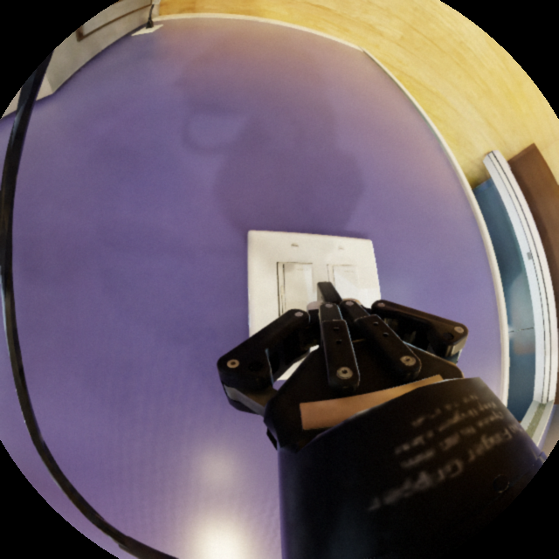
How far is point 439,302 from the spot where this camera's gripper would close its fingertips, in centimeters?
18.5

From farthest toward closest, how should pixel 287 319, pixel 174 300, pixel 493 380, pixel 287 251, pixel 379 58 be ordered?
pixel 379 58 > pixel 493 380 > pixel 287 251 > pixel 174 300 > pixel 287 319

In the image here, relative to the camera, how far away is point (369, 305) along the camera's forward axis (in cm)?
19.4

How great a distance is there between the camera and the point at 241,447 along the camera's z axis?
0.14 meters

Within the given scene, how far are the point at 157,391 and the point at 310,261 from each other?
166mm

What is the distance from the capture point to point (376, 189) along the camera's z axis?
0.823ft

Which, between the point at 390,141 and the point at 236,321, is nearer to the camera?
the point at 236,321

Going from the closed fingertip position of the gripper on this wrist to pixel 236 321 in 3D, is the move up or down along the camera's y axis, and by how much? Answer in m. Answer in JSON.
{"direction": "down", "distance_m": 0.022}

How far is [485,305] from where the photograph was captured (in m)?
0.27

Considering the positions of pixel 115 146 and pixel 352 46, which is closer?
pixel 115 146

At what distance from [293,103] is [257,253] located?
0.26 meters

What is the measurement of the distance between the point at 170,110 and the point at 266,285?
262 mm

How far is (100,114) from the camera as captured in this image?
0.18 m

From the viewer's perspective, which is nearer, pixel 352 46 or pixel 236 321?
pixel 236 321

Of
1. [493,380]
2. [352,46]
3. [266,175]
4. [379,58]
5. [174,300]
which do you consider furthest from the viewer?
[379,58]

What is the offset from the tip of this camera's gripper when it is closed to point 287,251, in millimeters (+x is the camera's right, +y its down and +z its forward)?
(-27, -34, 17)

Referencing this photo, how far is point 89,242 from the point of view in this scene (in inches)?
5.79

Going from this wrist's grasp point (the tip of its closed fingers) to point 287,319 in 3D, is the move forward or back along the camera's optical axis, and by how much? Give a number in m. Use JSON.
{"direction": "back", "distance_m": 0.055}

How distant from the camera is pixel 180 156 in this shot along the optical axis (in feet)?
0.63

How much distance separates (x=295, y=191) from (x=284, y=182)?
0.01 m

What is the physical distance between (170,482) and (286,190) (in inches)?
11.57

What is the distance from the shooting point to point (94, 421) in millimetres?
111

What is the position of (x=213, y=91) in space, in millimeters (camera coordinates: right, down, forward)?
(-97, -276, 233)

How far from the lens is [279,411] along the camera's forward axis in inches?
2.52

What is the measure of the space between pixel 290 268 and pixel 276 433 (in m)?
0.14

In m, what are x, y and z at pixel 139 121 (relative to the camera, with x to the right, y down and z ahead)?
(-0.177, -0.199, 0.190)

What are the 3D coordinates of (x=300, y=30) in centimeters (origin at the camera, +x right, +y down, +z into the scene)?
(8.3, -100.4, 47.9)
